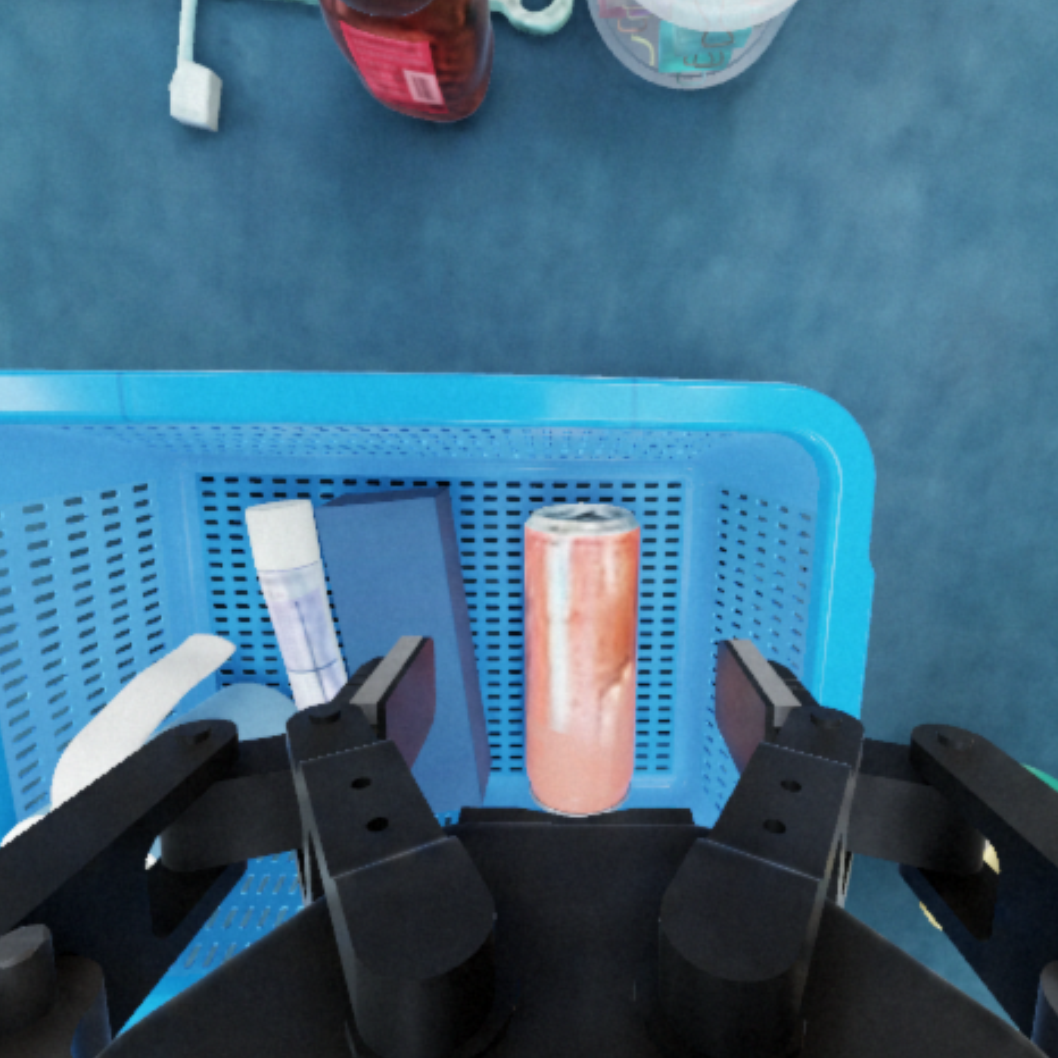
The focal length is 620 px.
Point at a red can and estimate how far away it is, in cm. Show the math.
Position in the image: (593, 727)
Edge pixels: (525, 660), (635, 660)
Size in pixels = 635 − 525 = 110 px
Actual size ≈ 5.3 cm
Distance = focal length × actual size / size in pixels = 620 × 5.3 / 110 = 29.9 cm
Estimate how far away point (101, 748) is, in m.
0.225
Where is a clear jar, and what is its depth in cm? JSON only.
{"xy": [652, 37], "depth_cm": 25.8}
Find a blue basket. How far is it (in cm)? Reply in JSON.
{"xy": [414, 437], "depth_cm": 25.2}
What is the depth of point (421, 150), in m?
0.294
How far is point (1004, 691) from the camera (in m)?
0.359
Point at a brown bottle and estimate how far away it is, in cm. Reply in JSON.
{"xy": [421, 28], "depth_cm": 22.3}
